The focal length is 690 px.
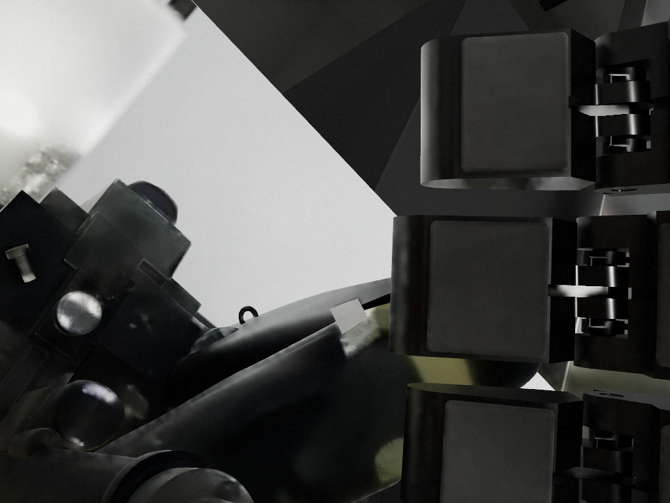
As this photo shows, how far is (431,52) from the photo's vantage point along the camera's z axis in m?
0.14

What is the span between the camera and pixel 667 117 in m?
0.13

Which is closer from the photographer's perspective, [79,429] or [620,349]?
[620,349]

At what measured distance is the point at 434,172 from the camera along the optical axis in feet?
0.45

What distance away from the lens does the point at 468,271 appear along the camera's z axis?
0.442 ft

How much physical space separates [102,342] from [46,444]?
0.316 feet

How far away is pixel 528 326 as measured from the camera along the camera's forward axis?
13.2 cm

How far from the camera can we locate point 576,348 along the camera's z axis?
0.14 metres

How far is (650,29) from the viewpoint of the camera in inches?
5.22

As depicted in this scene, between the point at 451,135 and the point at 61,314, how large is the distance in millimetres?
217

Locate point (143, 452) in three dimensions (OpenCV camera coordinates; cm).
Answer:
(-5.4, 5.7, 19.5)

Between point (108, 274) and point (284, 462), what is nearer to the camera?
point (284, 462)

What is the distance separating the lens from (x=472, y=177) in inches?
5.29

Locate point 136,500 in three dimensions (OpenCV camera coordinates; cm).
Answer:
(-4.5, 5.7, 15.7)

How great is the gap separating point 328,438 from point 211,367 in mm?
113

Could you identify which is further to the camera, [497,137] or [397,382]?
[397,382]

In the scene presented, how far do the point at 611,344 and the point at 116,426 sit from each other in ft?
0.62

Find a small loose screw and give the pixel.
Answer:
[19,257]
